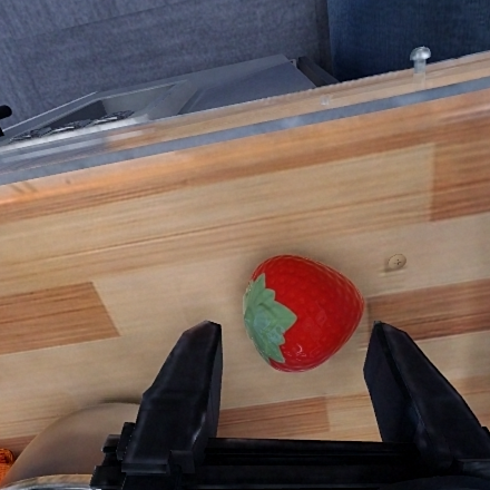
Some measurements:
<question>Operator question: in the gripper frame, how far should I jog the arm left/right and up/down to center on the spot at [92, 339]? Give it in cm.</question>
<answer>left by 8.7 cm; down by 2.6 cm</answer>
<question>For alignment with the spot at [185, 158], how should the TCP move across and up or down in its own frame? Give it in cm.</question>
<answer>left by 3.7 cm; up by 5.7 cm</answer>
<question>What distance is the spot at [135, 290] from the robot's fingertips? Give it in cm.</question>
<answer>approximately 6.9 cm</answer>
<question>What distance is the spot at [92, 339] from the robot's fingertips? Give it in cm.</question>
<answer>approximately 9.5 cm</answer>
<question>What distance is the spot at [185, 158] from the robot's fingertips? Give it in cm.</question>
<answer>approximately 7.3 cm</answer>
